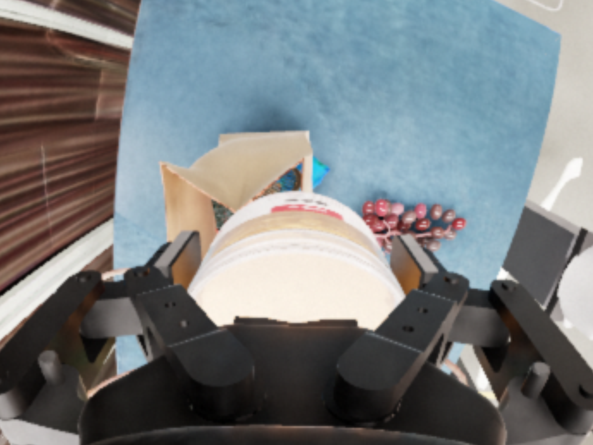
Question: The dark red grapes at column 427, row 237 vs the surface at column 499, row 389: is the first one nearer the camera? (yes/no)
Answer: no

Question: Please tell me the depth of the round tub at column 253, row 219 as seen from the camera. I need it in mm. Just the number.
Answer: 135

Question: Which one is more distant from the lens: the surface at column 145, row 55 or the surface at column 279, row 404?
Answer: surface at column 145, row 55

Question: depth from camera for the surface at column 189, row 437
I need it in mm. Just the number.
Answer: 27

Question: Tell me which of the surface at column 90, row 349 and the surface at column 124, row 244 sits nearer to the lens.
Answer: surface at column 90, row 349

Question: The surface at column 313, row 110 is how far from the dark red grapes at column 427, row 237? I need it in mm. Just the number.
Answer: 229

